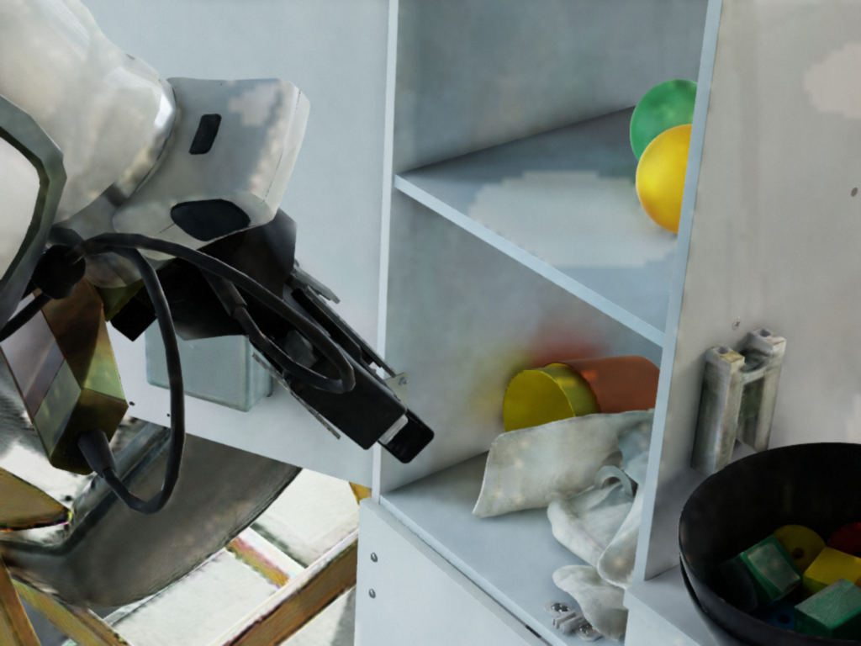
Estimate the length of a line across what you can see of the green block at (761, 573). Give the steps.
Actual span: about 3.9 cm
Opposite edges: (730, 592), (791, 557)
Span in the image = sqrt((791 - 730)^2 + (592 - 557)^2) = 70 px
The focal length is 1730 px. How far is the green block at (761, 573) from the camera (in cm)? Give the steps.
Distance = focal length * actual span / span in the image = 1730 * 3.9 / 70 = 96.4 cm
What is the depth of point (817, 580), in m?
0.93
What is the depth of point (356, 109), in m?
1.07
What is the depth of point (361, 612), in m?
1.24
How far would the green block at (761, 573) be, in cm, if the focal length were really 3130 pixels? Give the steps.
Distance = focal length * actual span / span in the image = 3130 * 3.9 / 70 = 174.4 cm
